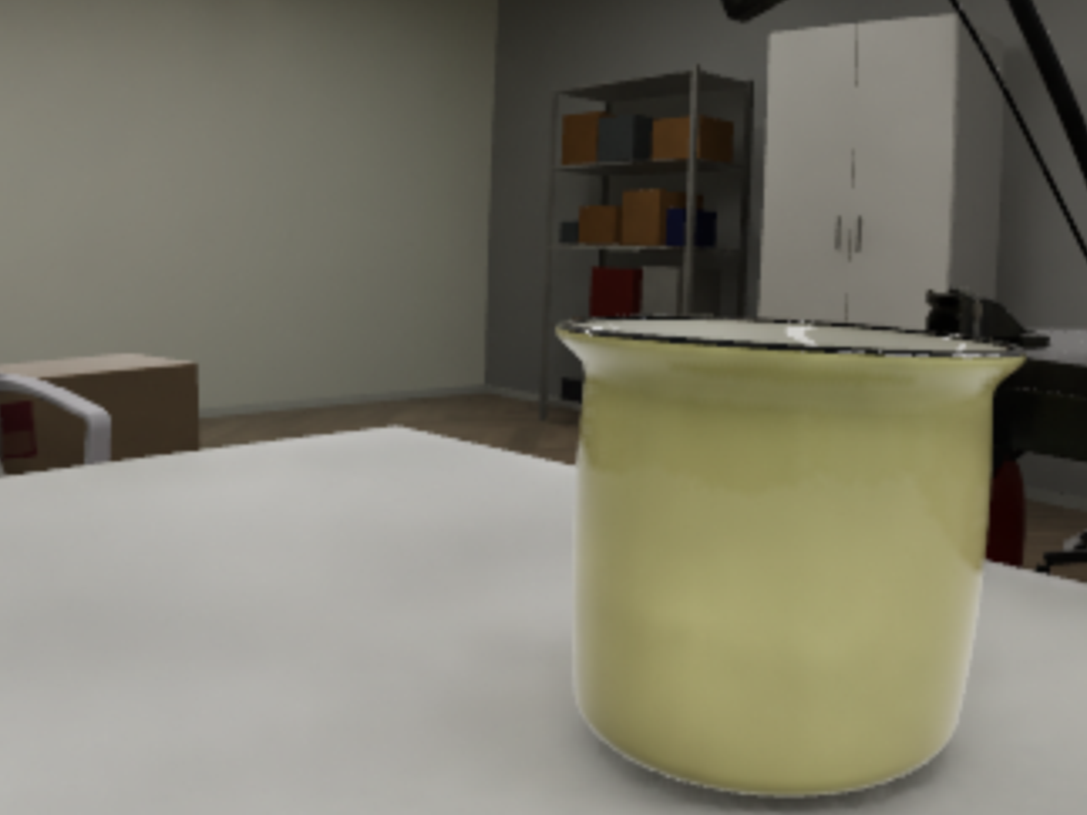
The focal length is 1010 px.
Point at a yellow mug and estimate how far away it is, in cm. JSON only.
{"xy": [805, 665], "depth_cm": 17.1}
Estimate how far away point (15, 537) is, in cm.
34.0
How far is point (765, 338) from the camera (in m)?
0.245
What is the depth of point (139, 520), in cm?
37.2
